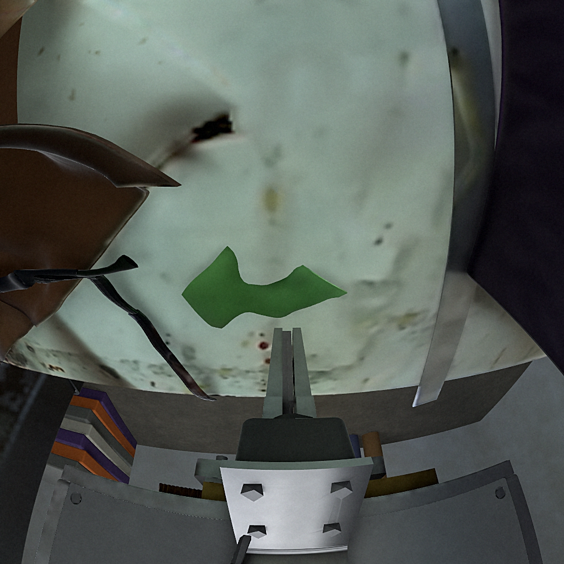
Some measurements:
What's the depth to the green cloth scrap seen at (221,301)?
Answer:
17.6 cm.
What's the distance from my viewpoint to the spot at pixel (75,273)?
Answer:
Around 12.3 cm.
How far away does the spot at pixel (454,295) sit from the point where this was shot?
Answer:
Maybe 19.2 cm.
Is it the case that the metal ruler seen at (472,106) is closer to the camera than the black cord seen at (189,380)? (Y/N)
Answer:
Y
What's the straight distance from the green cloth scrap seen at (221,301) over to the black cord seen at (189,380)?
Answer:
Looks like 7.3 cm.
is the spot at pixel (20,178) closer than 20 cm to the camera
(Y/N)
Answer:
Y
